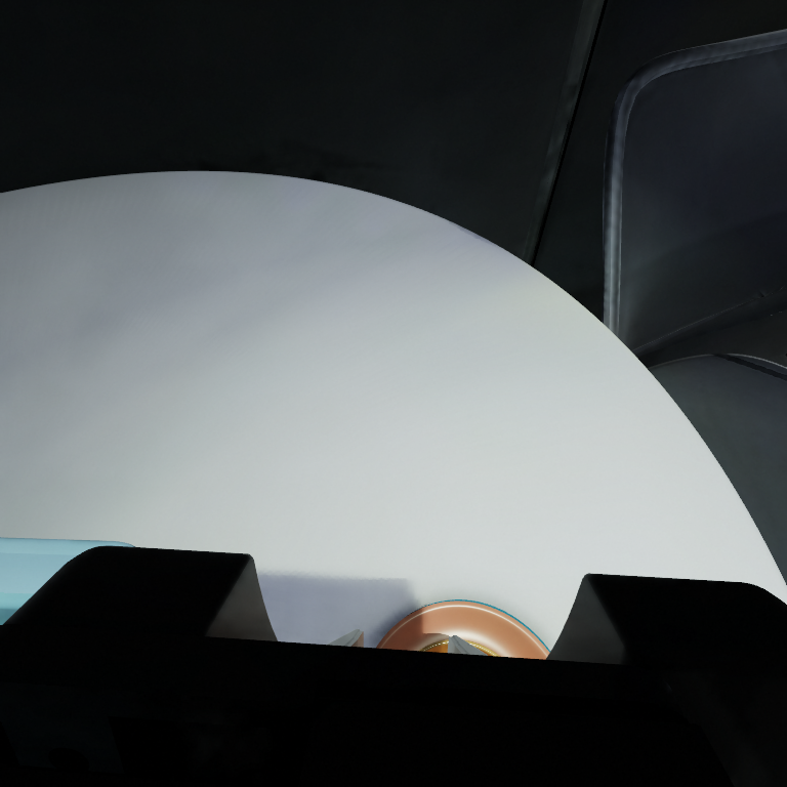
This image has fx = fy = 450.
The alignment correction needed for the spot at pixel 495,385 in the gripper's frame is 0.060 m right and 0.014 m up.
In the camera picture, the jaws need to travel toward the spot at pixel 232,271 by going up.
The forward distance from the fingertips along the approach axis to the spot at pixel 299,505 is 0.122 m.
For alignment with the spot at pixel 232,271, the direction of travel is left.
